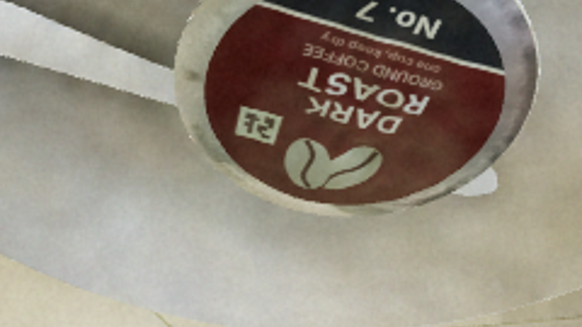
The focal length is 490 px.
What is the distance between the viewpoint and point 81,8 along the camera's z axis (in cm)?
11.2

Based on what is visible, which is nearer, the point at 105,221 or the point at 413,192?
the point at 413,192

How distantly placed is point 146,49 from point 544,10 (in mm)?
88

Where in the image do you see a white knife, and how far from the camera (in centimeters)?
(25, 35), 9.9 centimeters

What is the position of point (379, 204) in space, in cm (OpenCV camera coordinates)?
(1.6, 0.8, 8.7)

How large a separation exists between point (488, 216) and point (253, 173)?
0.09 m

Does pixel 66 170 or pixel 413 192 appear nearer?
pixel 413 192

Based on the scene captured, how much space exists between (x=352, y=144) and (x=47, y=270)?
111 millimetres

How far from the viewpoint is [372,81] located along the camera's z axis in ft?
0.22

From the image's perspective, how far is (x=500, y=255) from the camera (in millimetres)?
148

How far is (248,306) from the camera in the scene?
0.16 metres

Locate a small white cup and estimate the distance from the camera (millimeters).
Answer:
[432,93], 67 millimeters

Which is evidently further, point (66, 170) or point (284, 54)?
point (66, 170)

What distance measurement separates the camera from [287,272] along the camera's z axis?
163 millimetres

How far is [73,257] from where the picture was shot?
0.14 metres

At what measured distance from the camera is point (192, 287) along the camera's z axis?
16.0 centimetres

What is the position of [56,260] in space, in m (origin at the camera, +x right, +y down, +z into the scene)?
(-0.069, 0.029, 0.143)

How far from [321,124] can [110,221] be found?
0.10 metres

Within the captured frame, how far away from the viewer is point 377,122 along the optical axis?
0.234 ft
